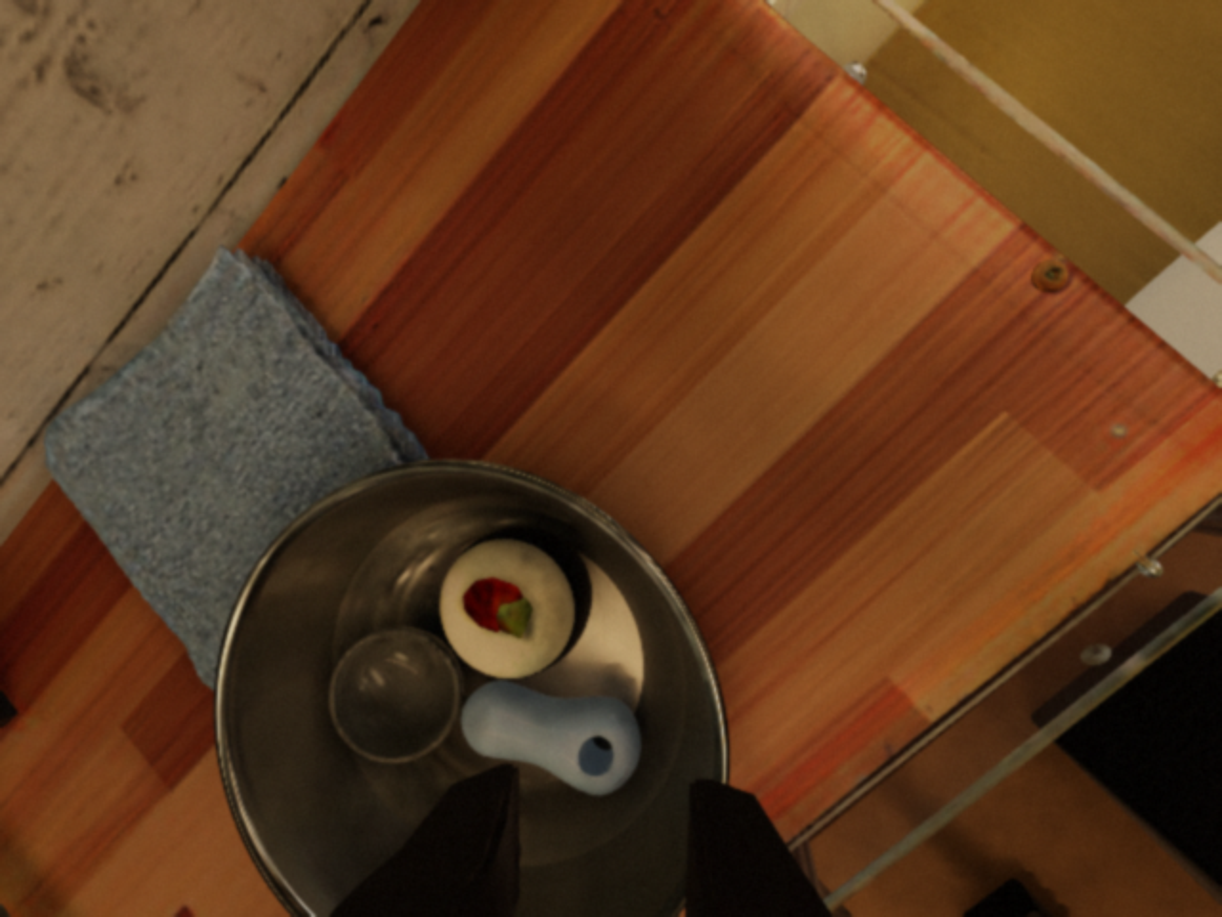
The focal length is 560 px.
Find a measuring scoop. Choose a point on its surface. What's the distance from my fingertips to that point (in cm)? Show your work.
Where the fingertips would meet: pixel (598, 823), depth ~ 9.5 cm
Measuring scoop: pixel (390, 682), depth ~ 16.3 cm
Forward = object depth - fingertip depth = 16.3 - 9.5 = 6.8 cm
Right of the fingertips ~ -6.3 cm
Down from the fingertips ~ 0.3 cm
Straight-line distance = sqrt(forward**2 + right**2 + down**2) = sqrt(6.8**2 + (-6.3)**2 + 0.3**2) = 9.3 cm
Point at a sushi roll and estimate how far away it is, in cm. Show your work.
Position in the image: (499, 604)
Edges: (461, 657), (571, 546)
Span in pixels = sqrt((571 - 461)**2 + (657 - 546)**2) = 156 px
Actual span ~ 3.7 cm
Depth = focal length * actual span / span in pixels = 560 * 3.7 / 156 = 13.3 cm
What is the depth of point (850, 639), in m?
0.146
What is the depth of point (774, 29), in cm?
14.6
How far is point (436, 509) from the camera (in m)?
0.151
